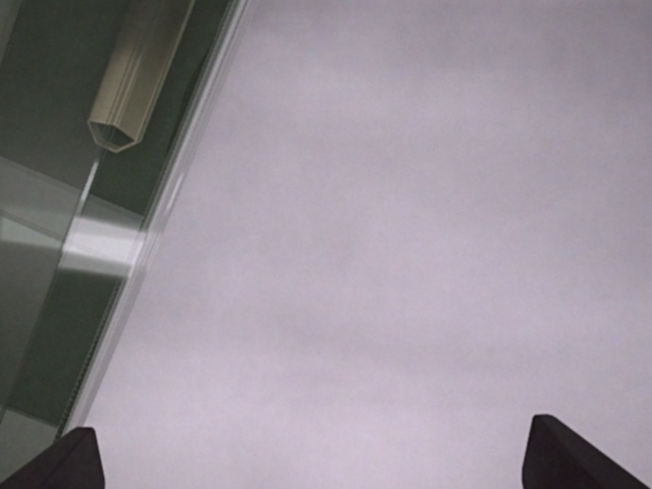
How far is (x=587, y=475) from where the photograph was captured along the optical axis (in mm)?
86

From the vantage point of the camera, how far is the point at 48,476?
0.296ft

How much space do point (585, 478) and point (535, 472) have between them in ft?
0.066

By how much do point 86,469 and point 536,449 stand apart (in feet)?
0.226

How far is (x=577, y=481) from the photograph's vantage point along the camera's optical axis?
0.089 meters

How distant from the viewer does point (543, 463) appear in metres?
0.102

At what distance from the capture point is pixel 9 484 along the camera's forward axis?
8.8 centimetres

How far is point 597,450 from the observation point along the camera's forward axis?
0.304ft

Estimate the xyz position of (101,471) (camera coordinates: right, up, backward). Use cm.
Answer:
(-3.6, -3.7, -11.1)

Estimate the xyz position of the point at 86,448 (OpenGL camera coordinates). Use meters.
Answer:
(-0.036, -0.031, -0.104)

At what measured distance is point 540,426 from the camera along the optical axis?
10.4 cm

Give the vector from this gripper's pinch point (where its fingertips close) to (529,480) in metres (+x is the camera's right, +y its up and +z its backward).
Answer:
(0.034, -0.004, 0.002)

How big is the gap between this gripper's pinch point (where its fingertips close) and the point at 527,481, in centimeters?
3.5

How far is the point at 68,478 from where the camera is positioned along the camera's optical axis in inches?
3.81

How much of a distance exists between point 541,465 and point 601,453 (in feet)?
0.043

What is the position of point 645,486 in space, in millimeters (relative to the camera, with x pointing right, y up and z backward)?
(39, -29, -83)

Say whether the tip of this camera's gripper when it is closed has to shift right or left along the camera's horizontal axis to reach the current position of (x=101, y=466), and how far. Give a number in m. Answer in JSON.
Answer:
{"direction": "left", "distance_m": 0.034}

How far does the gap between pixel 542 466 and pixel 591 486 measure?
0.059 ft

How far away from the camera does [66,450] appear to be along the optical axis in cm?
9.8

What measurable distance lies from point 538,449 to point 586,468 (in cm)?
1.7
